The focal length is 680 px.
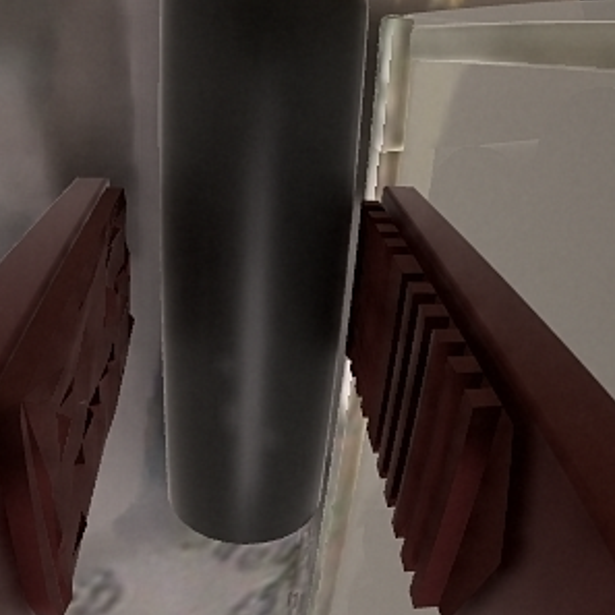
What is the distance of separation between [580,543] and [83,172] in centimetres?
6.8

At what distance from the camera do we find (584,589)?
0.102 feet

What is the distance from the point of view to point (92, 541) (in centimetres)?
10.4

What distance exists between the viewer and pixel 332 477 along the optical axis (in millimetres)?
124

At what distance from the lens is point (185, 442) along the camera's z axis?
8.5 cm

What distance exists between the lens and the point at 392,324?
0.062 m

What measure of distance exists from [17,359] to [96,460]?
2.1 cm

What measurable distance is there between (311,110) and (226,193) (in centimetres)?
1.2

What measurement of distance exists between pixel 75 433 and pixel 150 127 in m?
0.045

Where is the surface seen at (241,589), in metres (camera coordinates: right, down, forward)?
(-0.012, 0.058, 0.130)

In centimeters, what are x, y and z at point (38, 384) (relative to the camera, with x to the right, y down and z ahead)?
(-1.7, 0.5, 4.0)

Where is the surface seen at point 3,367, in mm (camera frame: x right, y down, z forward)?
(-19, 4, 39)

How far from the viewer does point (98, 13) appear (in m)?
0.070

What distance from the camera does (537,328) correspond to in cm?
4.8

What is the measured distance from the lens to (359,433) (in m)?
0.120

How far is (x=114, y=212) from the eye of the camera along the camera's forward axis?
0.067 metres
